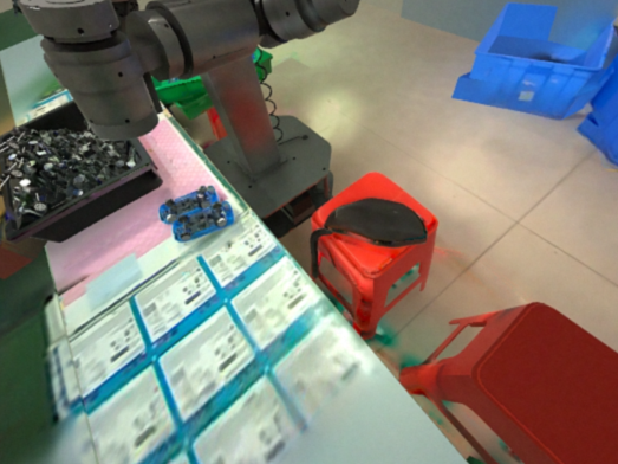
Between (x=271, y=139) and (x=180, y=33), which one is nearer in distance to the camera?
(x=180, y=33)

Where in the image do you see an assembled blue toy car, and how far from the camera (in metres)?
(220, 212), 0.575 metres

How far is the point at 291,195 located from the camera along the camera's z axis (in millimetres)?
1010

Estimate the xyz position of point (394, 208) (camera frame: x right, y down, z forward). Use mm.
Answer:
(245, -67, 761)

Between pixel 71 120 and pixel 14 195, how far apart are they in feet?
1.17

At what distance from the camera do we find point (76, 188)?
0.57m

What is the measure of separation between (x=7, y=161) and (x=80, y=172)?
10.27 inches

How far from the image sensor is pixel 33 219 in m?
0.55

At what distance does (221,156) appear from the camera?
1.17 m

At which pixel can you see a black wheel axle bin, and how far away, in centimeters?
(119, 187), 59.7 centimeters

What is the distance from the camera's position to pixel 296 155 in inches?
43.97

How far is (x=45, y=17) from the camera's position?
0.20m

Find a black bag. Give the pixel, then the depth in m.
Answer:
(368, 227), 0.734 m

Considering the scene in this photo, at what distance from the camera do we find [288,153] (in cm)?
113.0

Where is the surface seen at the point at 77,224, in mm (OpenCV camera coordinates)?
(-525, -18, 606)

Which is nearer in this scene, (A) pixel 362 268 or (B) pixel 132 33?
(B) pixel 132 33

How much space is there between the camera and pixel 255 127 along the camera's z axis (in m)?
0.92

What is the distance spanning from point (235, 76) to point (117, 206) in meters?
0.48

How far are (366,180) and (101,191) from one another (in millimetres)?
711

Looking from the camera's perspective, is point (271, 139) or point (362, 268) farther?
point (271, 139)
